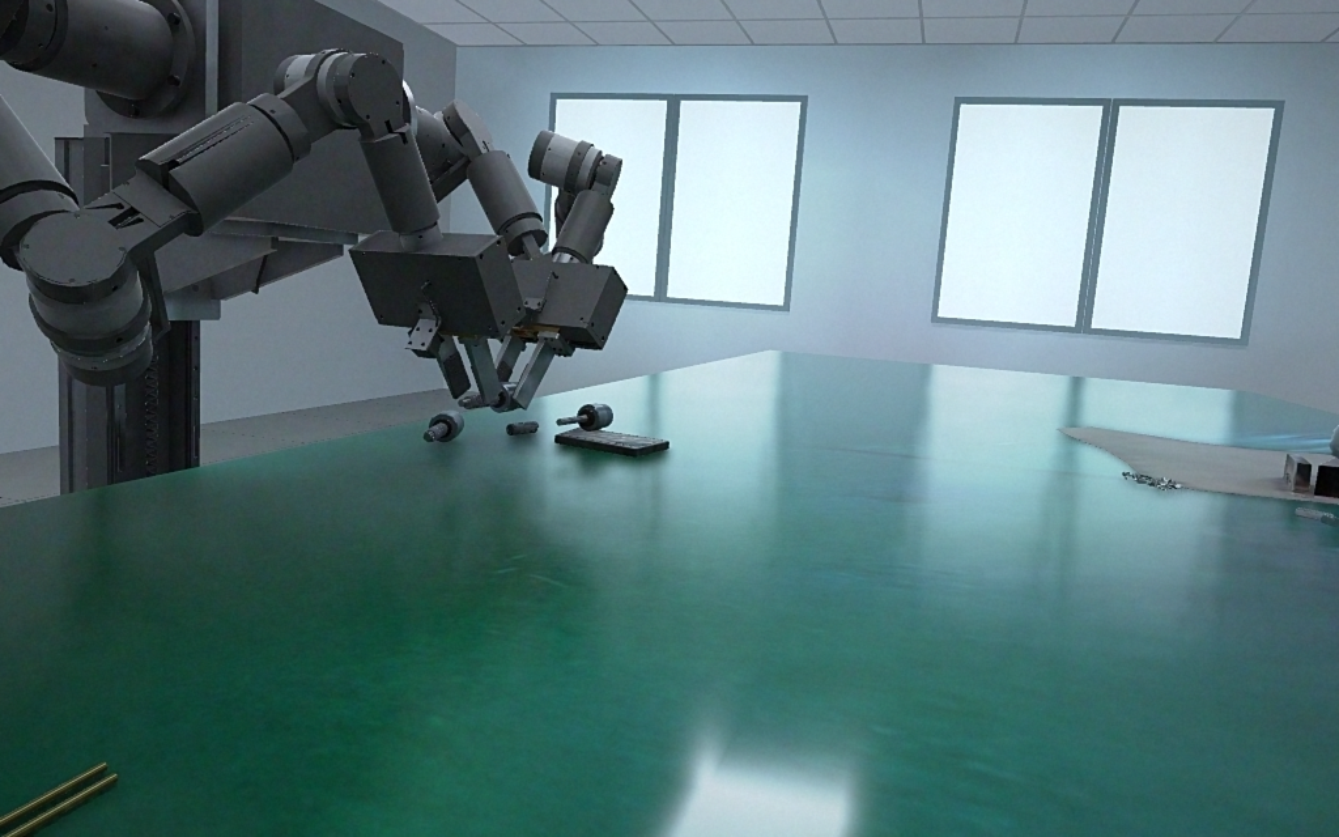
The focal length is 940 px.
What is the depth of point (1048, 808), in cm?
34.4
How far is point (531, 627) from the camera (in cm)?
48.9
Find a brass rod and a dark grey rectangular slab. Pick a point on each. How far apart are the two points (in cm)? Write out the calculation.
Brass rod: at (97, 789), depth ≈ 30.9 cm
Dark grey rectangular slab: at (613, 441), depth ≈ 104.1 cm
Gap across the image ≈ 15.9 cm
Depth gap = 104.1 − 30.9 = 73.2 cm
Straight-line distance = √(gap across the image² + depth gap²) = √(15.9² + 73.2²) = 74.9 cm
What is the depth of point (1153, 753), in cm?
39.5
